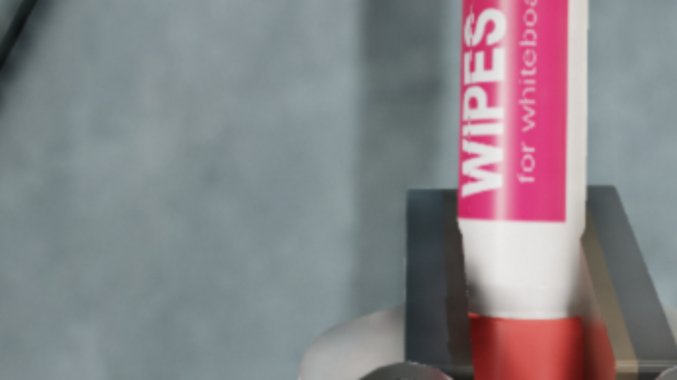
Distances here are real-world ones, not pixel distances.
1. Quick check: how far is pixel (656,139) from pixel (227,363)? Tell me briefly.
Best guess: 103 mm.
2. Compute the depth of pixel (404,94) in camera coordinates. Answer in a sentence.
I'd estimate 181 mm.
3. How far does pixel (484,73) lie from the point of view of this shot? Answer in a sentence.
It's roughly 109 mm from the lens.
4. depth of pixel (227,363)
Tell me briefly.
Maybe 189 mm.
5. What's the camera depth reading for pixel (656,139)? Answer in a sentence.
It's roughly 178 mm from the lens.
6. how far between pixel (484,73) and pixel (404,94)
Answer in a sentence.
It comes to 72 mm.
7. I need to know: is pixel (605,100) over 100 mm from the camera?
yes
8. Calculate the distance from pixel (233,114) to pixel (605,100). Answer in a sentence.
I get 79 mm.
